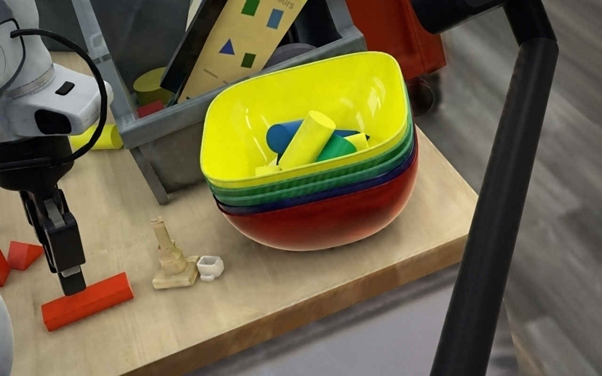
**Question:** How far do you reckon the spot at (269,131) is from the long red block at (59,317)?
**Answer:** 273 mm

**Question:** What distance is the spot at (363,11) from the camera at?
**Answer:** 2765 mm

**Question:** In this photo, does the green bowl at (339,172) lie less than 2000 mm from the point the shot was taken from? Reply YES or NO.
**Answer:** YES

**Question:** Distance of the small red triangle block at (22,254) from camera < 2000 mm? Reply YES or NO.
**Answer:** YES

